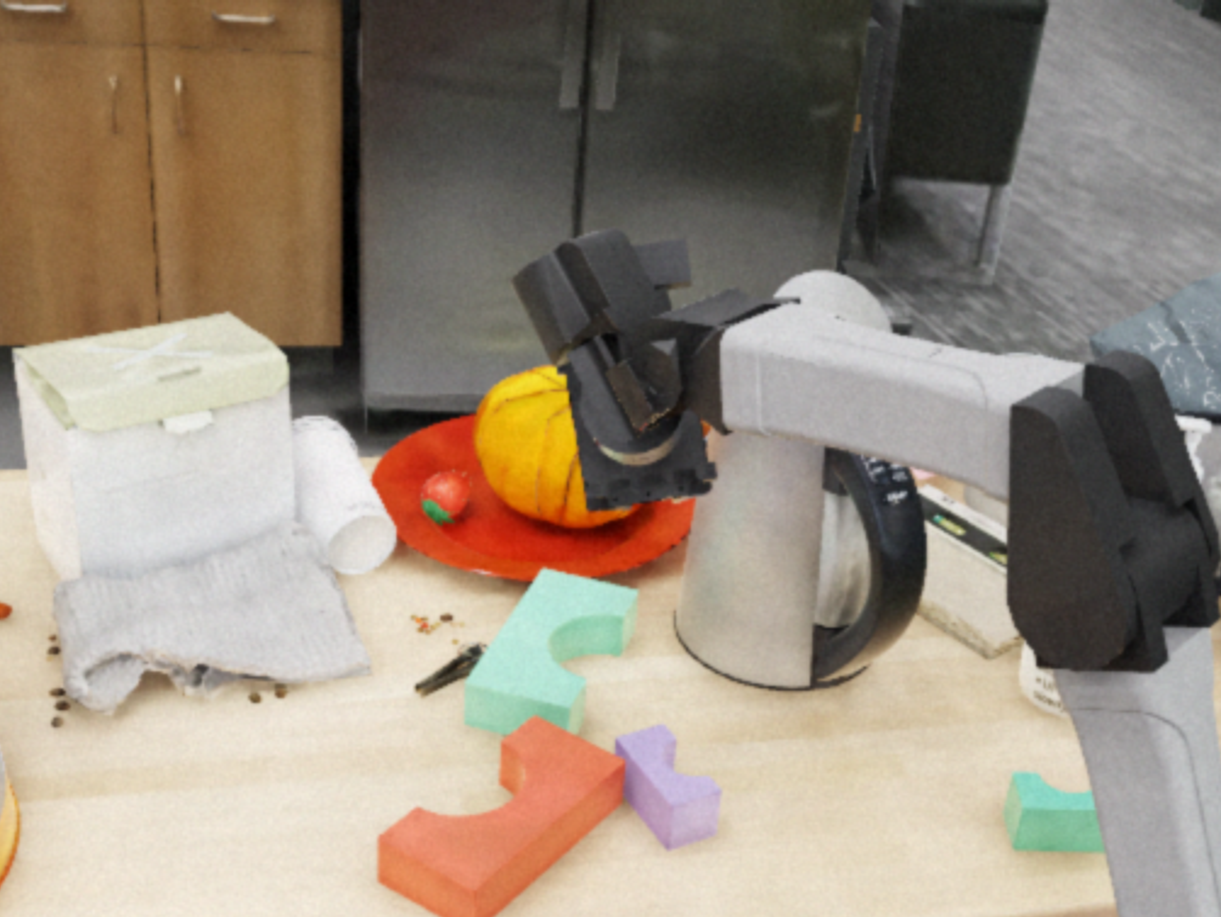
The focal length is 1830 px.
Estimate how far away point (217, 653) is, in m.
1.213
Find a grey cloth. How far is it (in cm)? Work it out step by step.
Position in the image: (217, 628)
Opposite edges: (61, 639), (345, 595)
Size in pixels = √((345 − 61)² + (639 − 595)²) = 287 px
True size ≈ 19.2 cm
Distance from the camera = focal length × true size ÷ size in pixels = 1830 × 19.2 ÷ 287 = 122.4 cm
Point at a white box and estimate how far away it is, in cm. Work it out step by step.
Position in the image: (149, 400)
Opposite edges: (29, 472), (291, 427)
Size in pixels = √((291 − 29)² + (472 − 427)²) = 266 px
True size ≈ 18.7 cm
Distance from the camera = focal length × true size ÷ size in pixels = 1830 × 18.7 ÷ 266 = 128.7 cm
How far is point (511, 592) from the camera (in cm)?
136.9
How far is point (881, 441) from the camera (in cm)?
88.3
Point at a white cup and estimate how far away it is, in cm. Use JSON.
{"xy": [334, 463], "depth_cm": 137.0}
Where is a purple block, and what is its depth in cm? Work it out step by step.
Position in the image: (657, 789)
Opposite edges: (625, 734), (707, 836)
Size in pixels = √((707 − 625)² + (836 − 734)²) = 131 px
True size ≈ 8.5 cm
Distance from the camera = focal length × true size ÷ size in pixels = 1830 × 8.5 ÷ 131 = 118.7 cm
